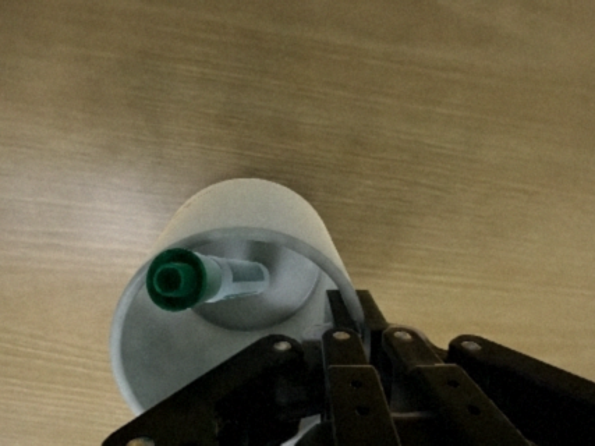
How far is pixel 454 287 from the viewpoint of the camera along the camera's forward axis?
0.932ft

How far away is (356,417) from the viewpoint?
0.265ft

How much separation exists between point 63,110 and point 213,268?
0.187m

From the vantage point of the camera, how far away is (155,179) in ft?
0.841

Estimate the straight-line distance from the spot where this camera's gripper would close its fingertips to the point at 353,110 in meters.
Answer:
0.141

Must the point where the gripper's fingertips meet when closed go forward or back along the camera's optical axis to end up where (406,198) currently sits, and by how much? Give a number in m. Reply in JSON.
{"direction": "forward", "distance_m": 0.101}

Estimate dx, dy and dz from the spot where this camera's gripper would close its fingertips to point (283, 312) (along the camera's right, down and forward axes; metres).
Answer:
(-0.028, 0.017, 0.074)

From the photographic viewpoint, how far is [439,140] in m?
0.264

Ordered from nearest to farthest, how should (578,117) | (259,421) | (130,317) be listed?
(259,421) < (130,317) < (578,117)

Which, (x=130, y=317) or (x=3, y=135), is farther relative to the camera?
(x=3, y=135)

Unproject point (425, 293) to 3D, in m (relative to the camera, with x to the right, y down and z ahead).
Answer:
(0.089, 0.049, 0.283)

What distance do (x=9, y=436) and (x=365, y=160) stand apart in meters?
0.321

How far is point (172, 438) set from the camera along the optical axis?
79 millimetres

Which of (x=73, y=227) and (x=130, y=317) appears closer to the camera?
(x=130, y=317)

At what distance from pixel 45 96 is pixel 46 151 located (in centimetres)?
3.3

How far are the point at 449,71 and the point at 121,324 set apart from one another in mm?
237

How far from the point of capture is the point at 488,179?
10.67 inches

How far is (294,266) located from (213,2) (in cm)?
16.6

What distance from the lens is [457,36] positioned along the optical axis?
253 millimetres

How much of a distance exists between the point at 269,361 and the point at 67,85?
22.7 centimetres

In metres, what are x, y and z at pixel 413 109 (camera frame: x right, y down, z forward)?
(0.074, -0.073, 0.259)

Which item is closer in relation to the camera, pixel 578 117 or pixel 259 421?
pixel 259 421

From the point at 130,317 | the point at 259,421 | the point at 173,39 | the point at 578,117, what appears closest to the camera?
the point at 259,421

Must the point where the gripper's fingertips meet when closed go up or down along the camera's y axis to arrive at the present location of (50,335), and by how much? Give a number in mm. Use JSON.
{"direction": "down", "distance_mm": 40}

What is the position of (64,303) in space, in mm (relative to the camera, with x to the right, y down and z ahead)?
(-159, 55, 268)

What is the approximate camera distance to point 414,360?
0.109 metres

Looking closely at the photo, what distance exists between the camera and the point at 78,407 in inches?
11.13
